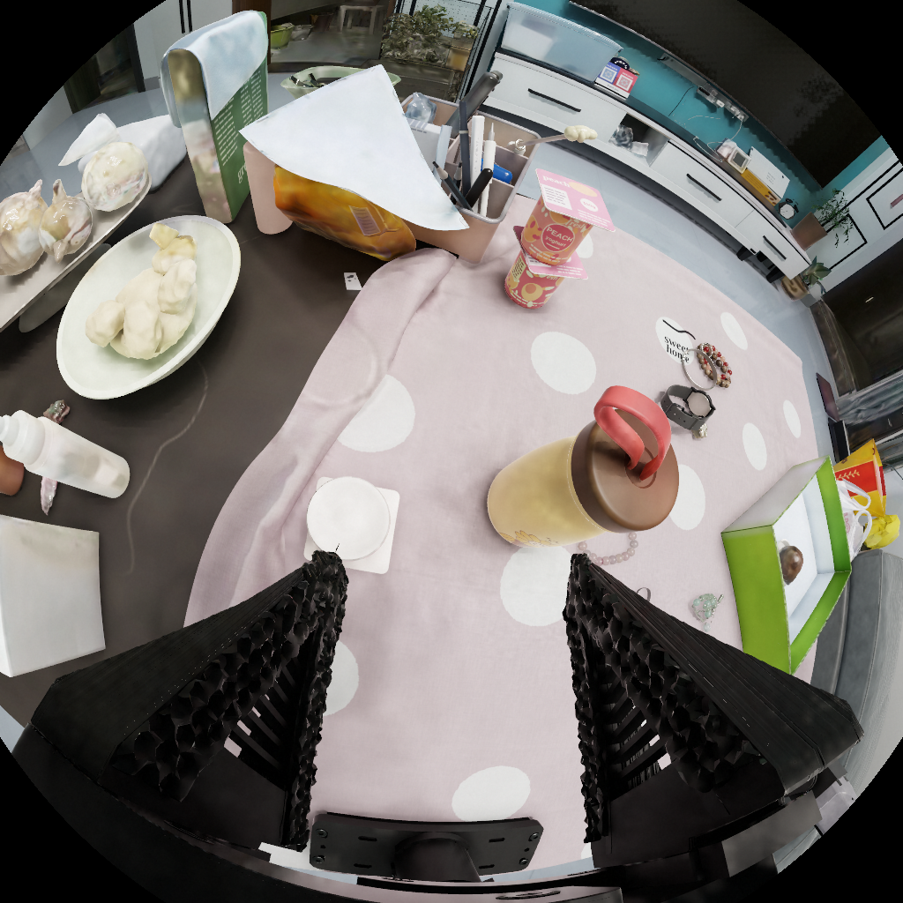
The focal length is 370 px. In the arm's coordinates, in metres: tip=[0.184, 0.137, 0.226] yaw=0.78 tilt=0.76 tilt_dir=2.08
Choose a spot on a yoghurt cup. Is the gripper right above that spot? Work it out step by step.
Yoghurt cup: at (367, 514)
Spot straight below the gripper: (397, 559)
Offset right in the picture ≈ -0.024 m
Offset up in the picture ≈ 0.025 m
Picture right, in the arm's axes = (cos(yaw), sin(yaw)) = (cos(0.78), sin(0.78)) = (0.711, 0.703)
Picture up, in the arm's axes = (-sin(yaw), cos(yaw)) = (-0.703, 0.711)
Move = offset right × picture right + offset up × picture up = -0.024 × (0.711, 0.703) + 0.025 × (-0.703, 0.711) = (-0.035, 0.001) m
New position = tip + move = (0.184, 0.137) + (-0.035, 0.001) = (0.149, 0.138) m
Length of the move = √((-0.035)² + 0.001²) = 0.035 m
Lined up (within 0.02 m)? 0.035 ≥ 0.02, so no
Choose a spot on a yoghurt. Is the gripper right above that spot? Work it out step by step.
Yoghurt: at (563, 228)
Spot straight below the gripper: (397, 559)
Offset right in the picture ≈ 0.098 m
Offset up in the picture ≈ 0.243 m
Picture right, in the arm's axes = (cos(yaw), sin(yaw)) = (cos(0.78), sin(0.78)) = (0.711, 0.703)
Picture up, in the arm's axes = (-sin(yaw), cos(yaw)) = (-0.703, 0.711)
Move = offset right × picture right + offset up × picture up = 0.098 × (0.711, 0.703) + 0.243 × (-0.703, 0.711) = (-0.101, 0.242) m
New position = tip + move = (0.184, 0.137) + (-0.101, 0.242) = (0.083, 0.379) m
Length of the move = √((-0.101)² + 0.242²) = 0.262 m
Lined up (within 0.02 m)? 0.262 ≥ 0.02, so no
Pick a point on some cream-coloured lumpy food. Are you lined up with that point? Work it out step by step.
Cream-coloured lumpy food: at (171, 279)
Spot straight below the gripper: (397, 559)
Offset right in the picture ≈ -0.198 m
Offset up in the picture ≈ 0.181 m
Picture right, in the arm's axes = (cos(yaw), sin(yaw)) = (cos(0.78), sin(0.78)) = (0.711, 0.703)
Picture up, in the arm's axes = (-sin(yaw), cos(yaw)) = (-0.703, 0.711)
Move = offset right × picture right + offset up × picture up = -0.198 × (0.711, 0.703) + 0.181 × (-0.703, 0.711) = (-0.268, -0.011) m
New position = tip + move = (0.184, 0.137) + (-0.268, -0.011) = (-0.084, 0.126) m
Length of the move = √((-0.268)² + (-0.011)²) = 0.268 m
Lined up (within 0.02 m)? 0.268 ≥ 0.02, so no
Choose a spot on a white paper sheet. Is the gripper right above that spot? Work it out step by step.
White paper sheet: at (318, 144)
Spot straight below the gripper: (397, 559)
Offset right in the picture ≈ -0.107 m
Offset up in the picture ≈ 0.310 m
Picture right, in the arm's axes = (cos(yaw), sin(yaw)) = (cos(0.78), sin(0.78)) = (0.711, 0.703)
Picture up, in the arm's axes = (-sin(yaw), cos(yaw)) = (-0.703, 0.711)
Move = offset right × picture right + offset up × picture up = -0.107 × (0.711, 0.703) + 0.310 × (-0.703, 0.711) = (-0.294, 0.145) m
New position = tip + move = (0.184, 0.137) + (-0.294, 0.145) = (-0.110, 0.282) m
Length of the move = √((-0.294)² + 0.145²) = 0.328 m
Lined up (within 0.02 m)? 0.328 ≥ 0.02, so no
